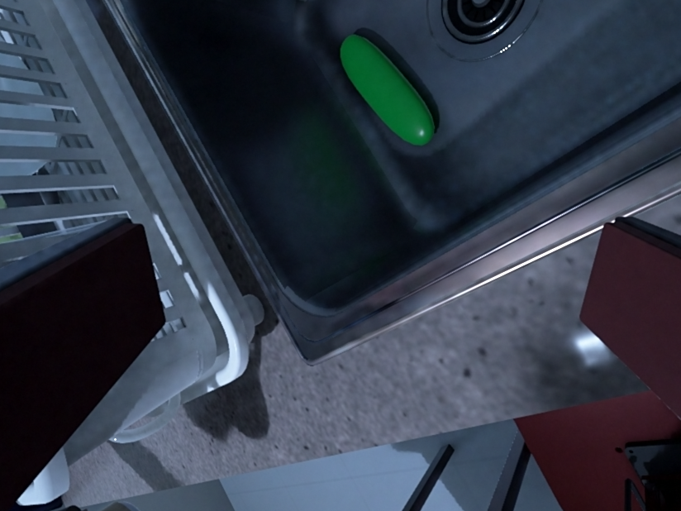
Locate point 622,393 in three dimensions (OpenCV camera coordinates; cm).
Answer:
(12.7, 6.2, 15.9)

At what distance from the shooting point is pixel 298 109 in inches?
15.92

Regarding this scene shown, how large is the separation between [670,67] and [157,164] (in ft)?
1.287

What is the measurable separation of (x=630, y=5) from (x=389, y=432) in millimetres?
373

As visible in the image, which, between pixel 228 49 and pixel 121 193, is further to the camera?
pixel 228 49

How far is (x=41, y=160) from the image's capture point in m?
0.254

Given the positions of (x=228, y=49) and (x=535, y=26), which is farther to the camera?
(x=228, y=49)

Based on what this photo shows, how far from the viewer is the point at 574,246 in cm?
15.6

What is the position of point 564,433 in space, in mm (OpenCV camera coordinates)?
(462, 367, 735)

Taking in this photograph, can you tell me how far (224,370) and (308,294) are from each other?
0.082 meters

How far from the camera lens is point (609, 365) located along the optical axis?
0.159 metres

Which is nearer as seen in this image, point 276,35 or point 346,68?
point 346,68

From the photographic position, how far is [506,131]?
0.350 m

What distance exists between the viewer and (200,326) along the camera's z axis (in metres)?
0.275

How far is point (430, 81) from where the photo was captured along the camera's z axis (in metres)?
0.387

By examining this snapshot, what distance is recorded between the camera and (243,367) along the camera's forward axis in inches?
10.75

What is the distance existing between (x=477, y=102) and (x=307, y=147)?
0.587 ft

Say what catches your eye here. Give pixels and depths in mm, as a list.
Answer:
- green capsule [404,110]: 376 mm
